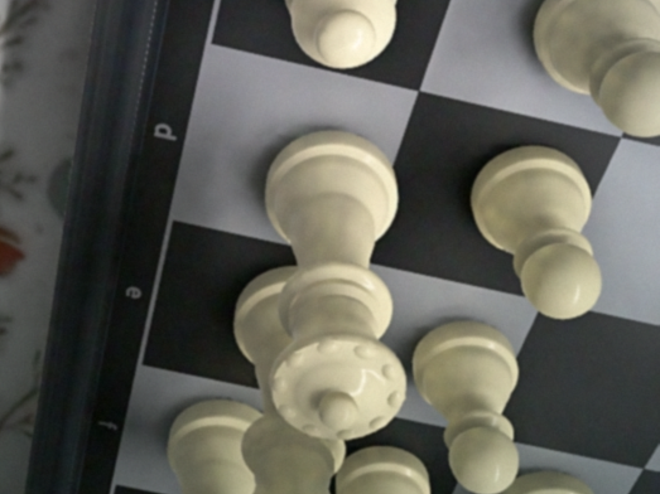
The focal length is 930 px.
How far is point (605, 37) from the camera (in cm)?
10.3
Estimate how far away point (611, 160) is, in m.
0.12
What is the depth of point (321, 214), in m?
0.11
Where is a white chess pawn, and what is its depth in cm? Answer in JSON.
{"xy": [482, 359], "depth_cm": 13.1}
